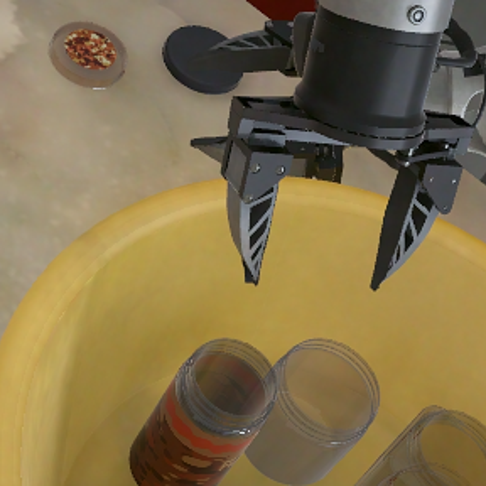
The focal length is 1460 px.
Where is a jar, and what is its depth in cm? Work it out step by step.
Position in the image: (218, 387)
Endpoints: (162, 394), (246, 447)
Apparent size = √((246 - 162)² + (447 - 394)²) = 99 px
Real size ≈ 6.3 cm
Distance from the camera = focal length · real size / apparent size = 1460 · 6.3 / 99 = 92.9 cm
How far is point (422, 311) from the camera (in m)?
1.052
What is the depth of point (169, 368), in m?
1.037
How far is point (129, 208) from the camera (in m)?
0.945
